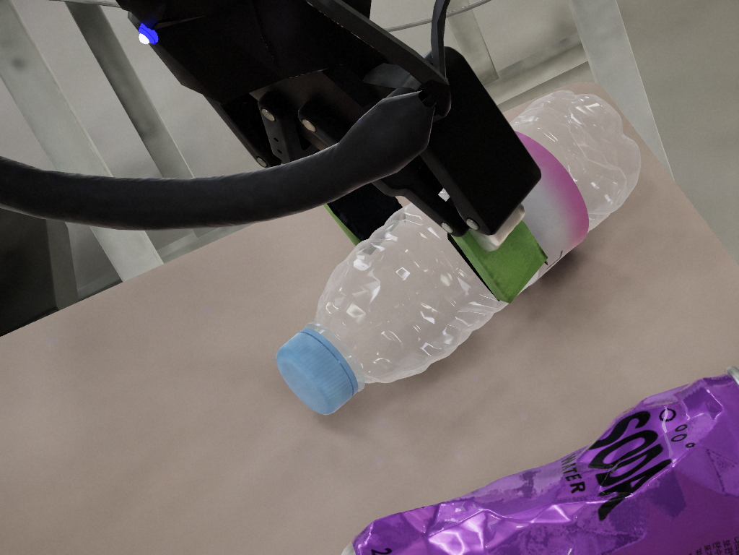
**Question:** Give me the depth of the spot at (733,431).
A: 21.1 cm B: 11.3 cm C: 39.4 cm
**Answer:** C: 39.4 cm

**Question:** Need depth of the spot at (394,101) from the camera.
A: 43.0 cm B: 19.7 cm C: 94.2 cm
**Answer:** A: 43.0 cm

**Question:** Range to the spot at (229,193)?
A: 46.7 cm B: 74.3 cm
**Answer:** A: 46.7 cm

**Question:** Which is at less depth: the spot at (444,143) or the spot at (159,442)?
A: the spot at (444,143) B: the spot at (159,442)
**Answer:** A: the spot at (444,143)

**Question:** How long would a straight line from the spot at (733,431) to the spot at (159,442) be?
A: 53.7 cm B: 26.8 cm
**Answer:** B: 26.8 cm

**Question:** How far into the scene is the spot at (216,328), counting from the camera?
A: 64.7 cm B: 22.0 cm C: 111.1 cm D: 37.7 cm
**Answer:** A: 64.7 cm

**Question:** camera to the spot at (546,544) distance pls
A: 101.5 cm B: 25.2 cm C: 63.8 cm D: 40.1 cm
**Answer:** D: 40.1 cm

